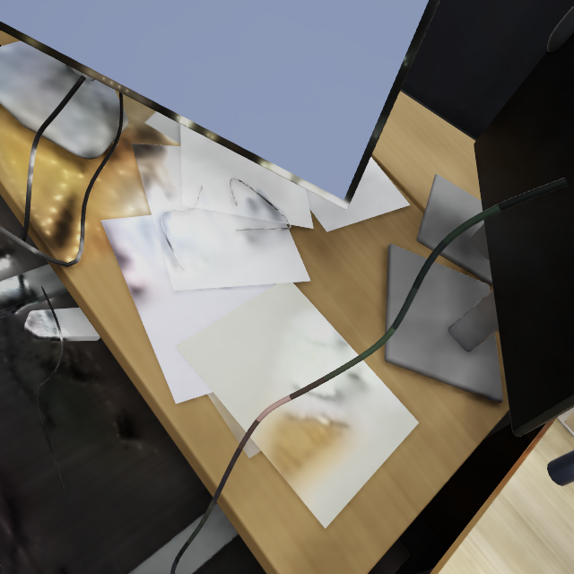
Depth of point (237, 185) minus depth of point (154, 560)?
-28.1 cm

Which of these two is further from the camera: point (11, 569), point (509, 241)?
point (11, 569)

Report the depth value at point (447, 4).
93.9 cm

